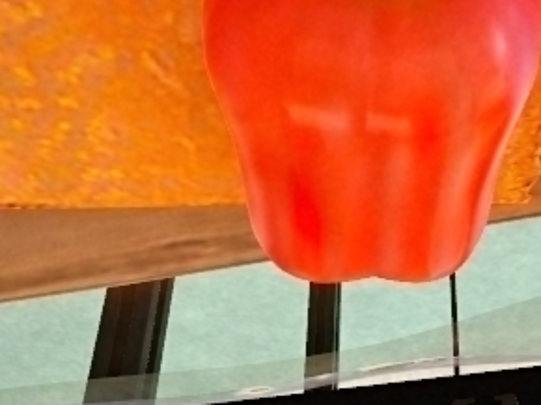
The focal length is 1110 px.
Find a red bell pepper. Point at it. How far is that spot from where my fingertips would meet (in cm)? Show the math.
Where the fingertips would meet: at (376, 303), depth: about 11.9 cm
Red bell pepper: at (370, 15), depth: about 13.9 cm
Forward = object depth - fingertip depth = 13.9 - 11.9 = 2.0 cm
Right of the fingertips: about -0.1 cm
Down from the fingertips: about -3.5 cm
Total distance = sqrt(forward^2 + right^2 + down^2) = sqrt(2.0^2 + (-0.1)^2 + (-3.5)^2) = 4.0 cm
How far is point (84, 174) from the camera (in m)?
0.210
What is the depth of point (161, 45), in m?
0.187
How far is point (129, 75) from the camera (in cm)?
19.2
